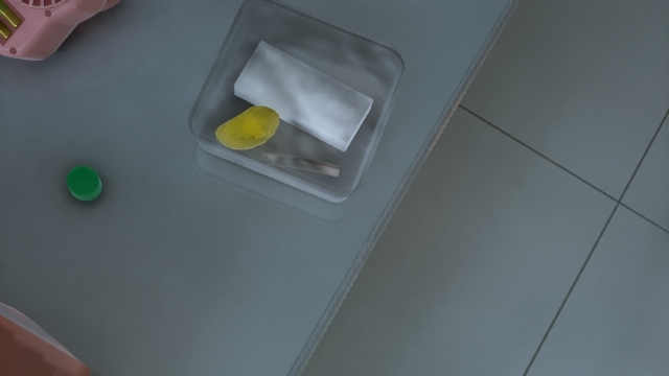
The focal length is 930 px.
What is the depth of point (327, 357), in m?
1.02
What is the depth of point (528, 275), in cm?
107.2
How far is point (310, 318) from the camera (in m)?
0.62
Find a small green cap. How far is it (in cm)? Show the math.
Pixel: (82, 177)
Edge pixels: (66, 183), (101, 183)
Size in pixels = 101 - 66 = 35 px
True size ≈ 2.4 cm
Depth = focal length * true size / size in pixels = 930 * 2.4 / 35 = 63.8 cm
